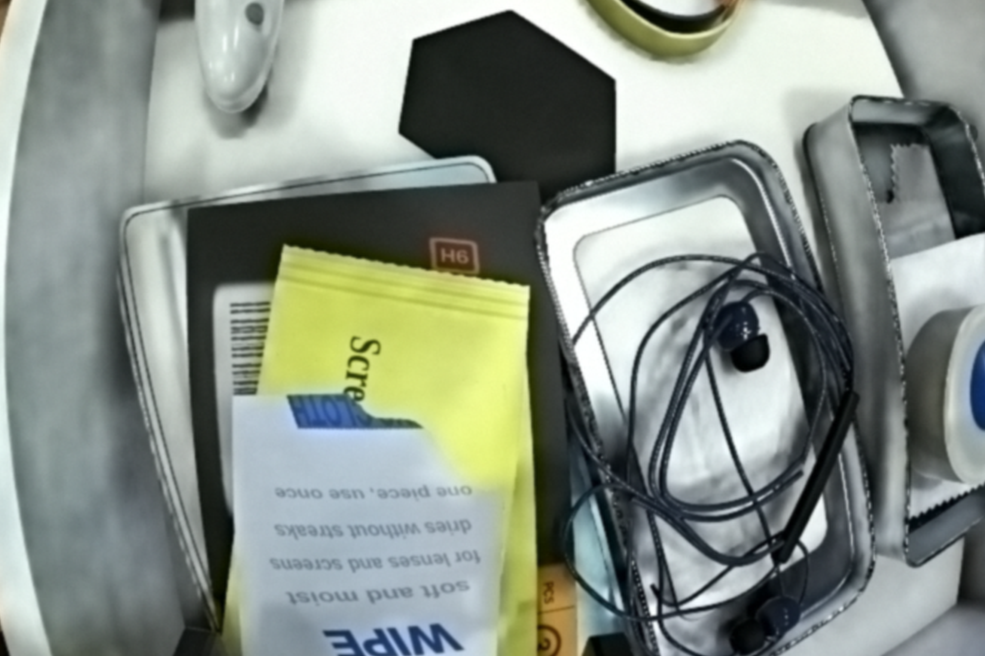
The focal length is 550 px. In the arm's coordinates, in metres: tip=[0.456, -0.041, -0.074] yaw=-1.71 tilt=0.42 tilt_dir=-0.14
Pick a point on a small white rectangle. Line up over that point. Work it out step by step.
Small white rectangle: pixel (409, 595)
Where the gripper would land: (407, 620)
Gap right in the image ≈ 0.001 m
Gap up in the image ≈ 0.006 m
Image right, in the arm's axes = (cos(yaw), sin(yaw)) = (cos(-1.71), sin(-1.71)) = (-0.139, -0.990)
Image up, in the arm's axes = (-sin(yaw), cos(yaw)) = (0.990, -0.139)
Move = gap right × image right + gap up × image up = 0.001 × (-0.139, -0.990) + 0.006 × (0.990, -0.139) = (0.006, -0.002) m
Goal = tip + move = (0.456, -0.041) + (0.006, -0.002) = (0.462, -0.043) m
Length of the move = √(0.006² + (-0.002)²) = 0.006 m
Lined up already (within 0.02 m)? 0.006 < 0.02, so yes
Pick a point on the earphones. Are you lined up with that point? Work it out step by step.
Earphones: pixel (772, 618)
Where the gripper would land: (407, 620)
Gap right in the image ≈ 0.104 m
Gap up in the image ≈ -0.021 m
Image right, in the arm's axes = (cos(yaw), sin(yaw)) = (cos(-1.71), sin(-1.71)) = (-0.139, -0.990)
Image up, in the arm's axes = (-sin(yaw), cos(yaw)) = (0.990, -0.139)
Move = gap right × image right + gap up × image up = 0.104 × (-0.139, -0.990) + (-0.021) × (0.990, -0.139) = (-0.035, -0.100) m
Goal = tip + move = (0.456, -0.041) + (-0.035, -0.100) = (0.421, -0.141) m
Length of the move = √((-0.035)² + (-0.100)²) = 0.106 m
Lined up (within 0.02 m)? 0.106 ≥ 0.02, so no
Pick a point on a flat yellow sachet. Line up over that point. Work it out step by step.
Flat yellow sachet: pixel (453, 353)
Where the gripper would land: (407, 620)
Gap right in the image ≈ 0.011 m
Gap up in the image ≈ 0.061 m
Image right, in the arm's axes = (cos(yaw), sin(yaw)) = (cos(-1.71), sin(-1.71)) = (-0.139, -0.990)
Image up, in the arm's axes = (-sin(yaw), cos(yaw)) = (0.990, -0.139)
Move = gap right × image right + gap up × image up = 0.011 × (-0.139, -0.990) + 0.061 × (0.990, -0.139) = (0.059, -0.019) m
Goal = tip + move = (0.456, -0.041) + (0.059, -0.019) = (0.515, -0.060) m
Length of the move = √(0.059² + (-0.019)²) = 0.062 m
Lined up already (within 0.02 m)? 0.062 ≥ 0.02, so no
